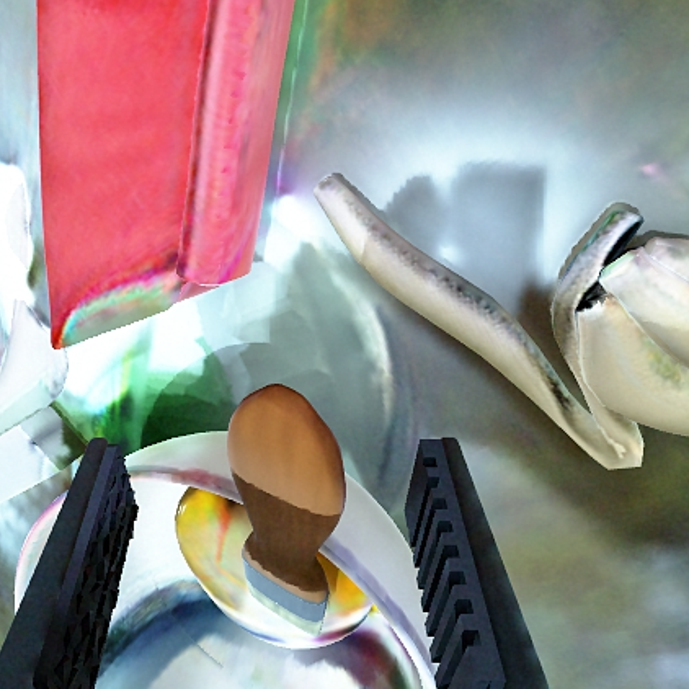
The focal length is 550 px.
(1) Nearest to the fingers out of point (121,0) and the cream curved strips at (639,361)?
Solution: It's the cream curved strips at (639,361) that's closer.
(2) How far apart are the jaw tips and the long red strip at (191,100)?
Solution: The long red strip at (191,100) is 11.6 centimeters away.
